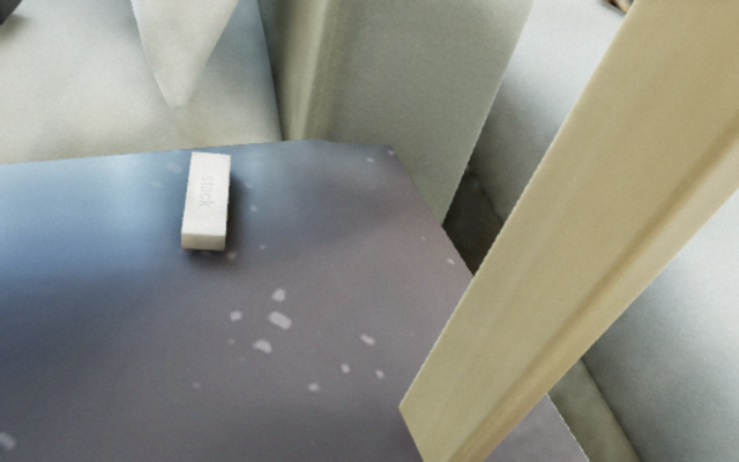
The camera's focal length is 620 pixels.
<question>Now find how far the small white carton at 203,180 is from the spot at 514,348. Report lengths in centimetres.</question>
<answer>24.9 cm</answer>
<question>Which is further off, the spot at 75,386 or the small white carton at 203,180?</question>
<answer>the small white carton at 203,180</answer>
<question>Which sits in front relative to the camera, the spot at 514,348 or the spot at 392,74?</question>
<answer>the spot at 514,348</answer>
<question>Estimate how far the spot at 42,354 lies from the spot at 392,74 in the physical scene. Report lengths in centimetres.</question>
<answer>28.7 cm</answer>
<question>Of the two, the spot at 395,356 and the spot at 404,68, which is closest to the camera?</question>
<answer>the spot at 395,356</answer>
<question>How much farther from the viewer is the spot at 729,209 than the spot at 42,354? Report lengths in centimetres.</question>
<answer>16.5 cm</answer>
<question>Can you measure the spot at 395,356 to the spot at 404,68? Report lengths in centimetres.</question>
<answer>21.0 cm</answer>
